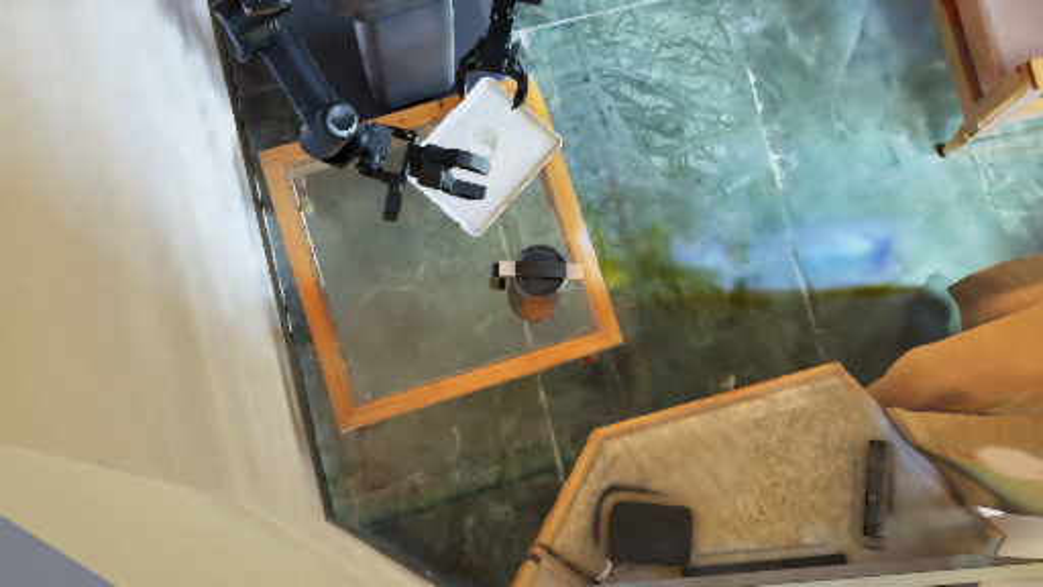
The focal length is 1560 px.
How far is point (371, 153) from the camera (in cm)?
286.6
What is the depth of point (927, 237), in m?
3.663
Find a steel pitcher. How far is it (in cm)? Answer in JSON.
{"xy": [538, 312], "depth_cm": 309.5}
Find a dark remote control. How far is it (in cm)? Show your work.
Location: (870, 510)
Endpoints: (874, 535), (880, 440)
Size in pixels = √((880 - 874)² + (535 - 440)²) = 95 px
Actual size ≈ 17.4 cm
Distance = focal length × actual size / size in pixels = 1560 × 17.4 / 95 = 285.7 cm
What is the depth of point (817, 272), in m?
3.638
